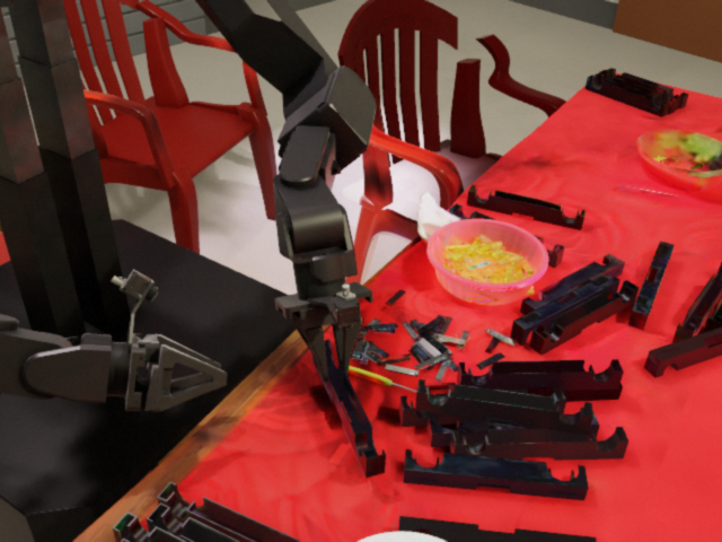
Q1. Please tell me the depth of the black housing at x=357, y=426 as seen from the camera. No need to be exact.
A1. 0.86 meters

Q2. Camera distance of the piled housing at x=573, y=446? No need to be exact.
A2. 0.83 meters

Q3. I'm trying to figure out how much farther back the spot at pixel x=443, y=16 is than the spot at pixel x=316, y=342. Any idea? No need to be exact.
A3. 0.88 meters

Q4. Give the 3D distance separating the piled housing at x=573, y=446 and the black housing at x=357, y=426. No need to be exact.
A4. 0.24 meters

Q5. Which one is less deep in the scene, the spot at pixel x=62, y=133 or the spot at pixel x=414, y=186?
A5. the spot at pixel x=62, y=133

